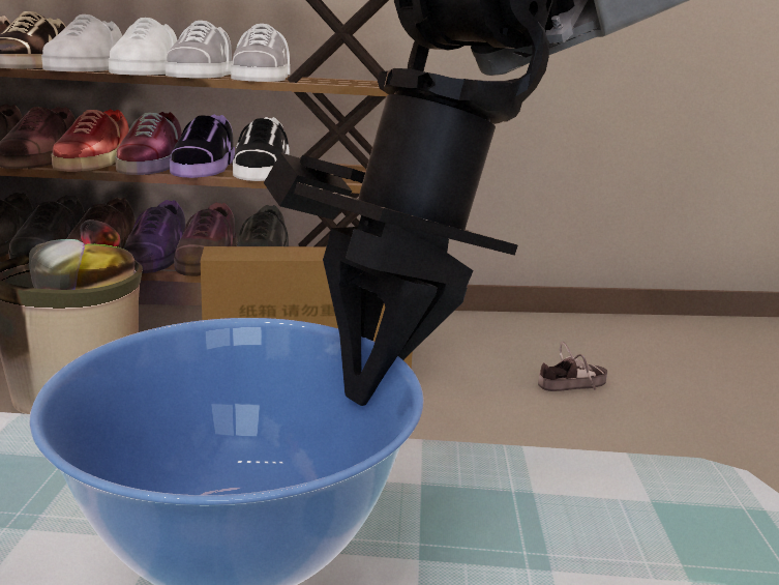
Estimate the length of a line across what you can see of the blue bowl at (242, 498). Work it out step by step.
True size ~ 13.6 cm
Opposite edges: (40, 451), (399, 451)
Apparent size = 399 - 40 = 359 px
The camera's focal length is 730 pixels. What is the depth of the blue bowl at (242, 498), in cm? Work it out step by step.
Depth = focal length * true size / apparent size = 730 * 13.6 / 359 = 27.7 cm
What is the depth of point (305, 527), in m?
0.278
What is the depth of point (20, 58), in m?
1.420
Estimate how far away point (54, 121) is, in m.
1.582
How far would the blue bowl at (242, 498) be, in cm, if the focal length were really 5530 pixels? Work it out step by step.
Depth = focal length * true size / apparent size = 5530 * 13.6 / 359 = 209.5 cm
